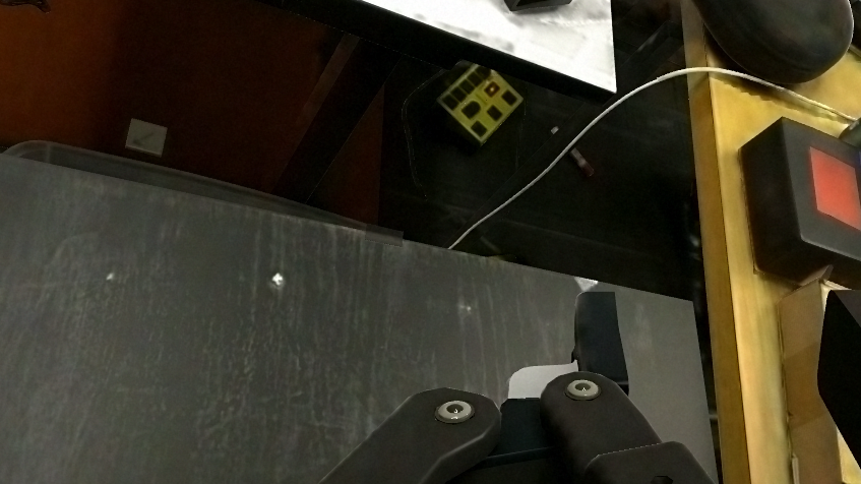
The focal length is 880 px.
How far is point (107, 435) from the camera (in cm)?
43.0
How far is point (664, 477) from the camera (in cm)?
9.6
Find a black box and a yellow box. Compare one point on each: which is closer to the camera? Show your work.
Black box: at (824, 219), depth: about 66.6 cm
Yellow box: at (482, 110), depth: about 163.3 cm
Compare the depths: 66.6 < 163.3
Answer: black box
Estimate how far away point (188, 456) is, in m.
0.445
